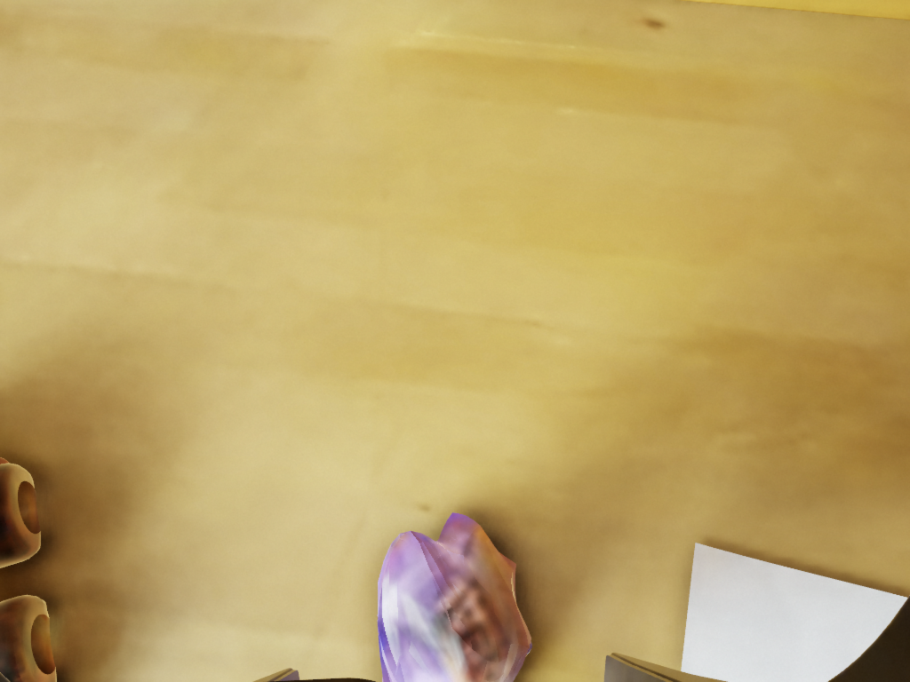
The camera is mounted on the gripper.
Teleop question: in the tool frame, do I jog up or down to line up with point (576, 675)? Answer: To aim directly at point (576, 675), the end effector must shift, in its own frame, down.
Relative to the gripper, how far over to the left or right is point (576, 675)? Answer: From here, 4 cm right.
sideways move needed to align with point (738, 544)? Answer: For point (738, 544): 9 cm right.
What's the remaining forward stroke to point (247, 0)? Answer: That'd be 20 cm.
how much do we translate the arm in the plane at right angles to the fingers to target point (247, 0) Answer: Needs 9 cm left and 18 cm up to point at point (247, 0).
